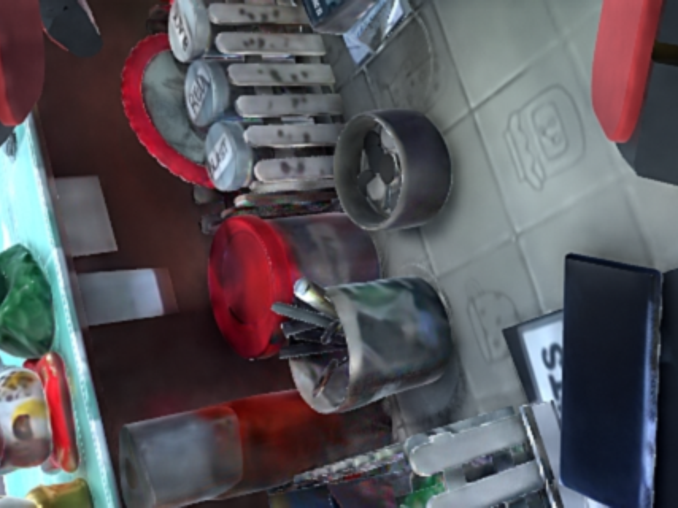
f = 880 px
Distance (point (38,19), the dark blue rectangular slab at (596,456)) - 49.6 centimetres.
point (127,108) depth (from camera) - 75.2 centimetres.
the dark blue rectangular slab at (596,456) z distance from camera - 56.6 centimetres.
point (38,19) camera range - 15.3 centimetres.
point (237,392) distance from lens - 78.9 centimetres.
